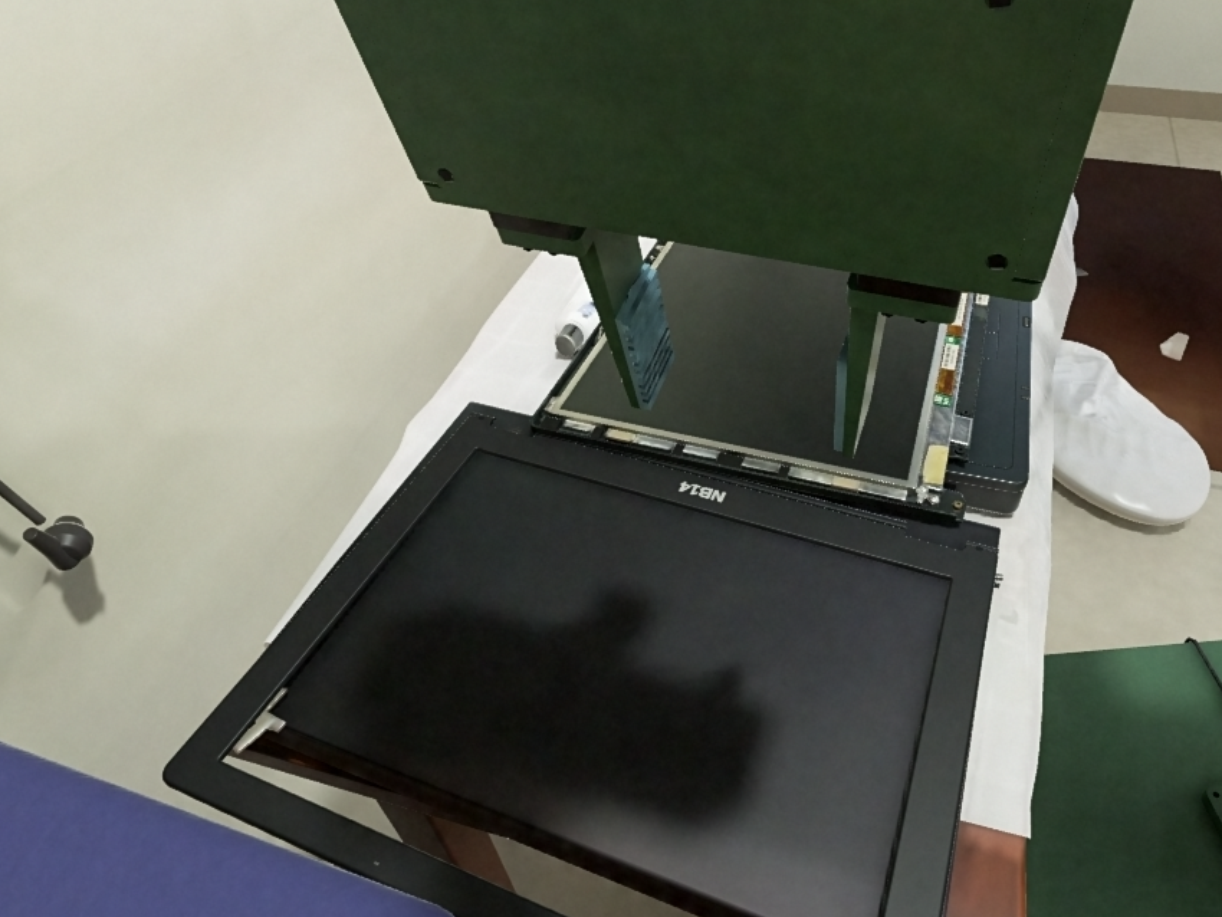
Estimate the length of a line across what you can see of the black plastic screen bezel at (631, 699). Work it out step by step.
Real size ~ 32.8 cm
Edge pixels: (323, 583), (957, 823)
Size in pixels = sqrt((957 - 323)**2 + (823 - 583)**2) = 678 px
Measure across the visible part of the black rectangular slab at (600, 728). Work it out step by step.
Real size ~ 19.1 cm
Edge pixels: (553, 856), (682, 507)
Size in pixels = sqrt((682 - 553)**2 + (856 - 507)**2) = 372 px
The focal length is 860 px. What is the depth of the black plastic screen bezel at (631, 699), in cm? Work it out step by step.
Depth = focal length * real size / size in pixels = 860 * 32.8 / 678 = 41.6 cm
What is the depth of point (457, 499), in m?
0.51
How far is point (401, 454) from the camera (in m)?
0.58
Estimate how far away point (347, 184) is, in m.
0.68
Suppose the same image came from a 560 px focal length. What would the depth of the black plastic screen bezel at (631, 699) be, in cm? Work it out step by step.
Depth = focal length * real size / size in pixels = 560 * 32.8 / 678 = 27.1 cm
